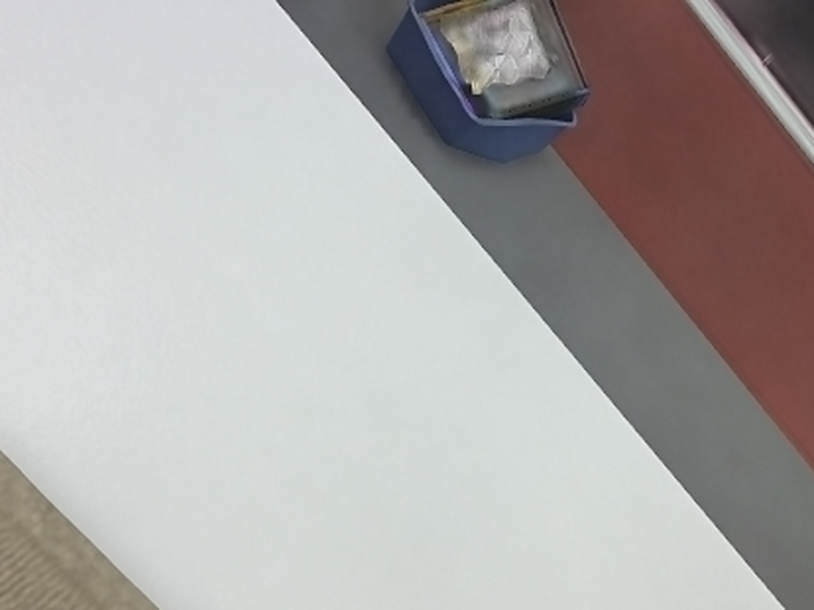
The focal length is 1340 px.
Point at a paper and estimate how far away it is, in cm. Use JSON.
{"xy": [516, 46], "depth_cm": 197.8}
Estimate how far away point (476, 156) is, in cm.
200.4
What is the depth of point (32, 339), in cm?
33.9
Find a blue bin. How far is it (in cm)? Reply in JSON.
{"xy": [522, 138], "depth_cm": 200.7}
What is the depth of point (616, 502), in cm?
46.3
